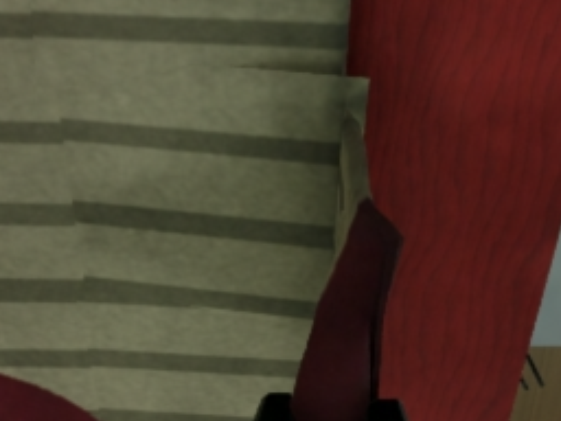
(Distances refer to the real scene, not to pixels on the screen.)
Prompt: How far is the point at (193, 220) from the point at (75, 82)?
Response: 0.05 metres

Prompt: Report the depth value at the point at (193, 220).
Response: 0.19 metres

Prompt: The point at (119, 413) further away than the point at (75, 82)? Reply YES or NO.
Response: YES

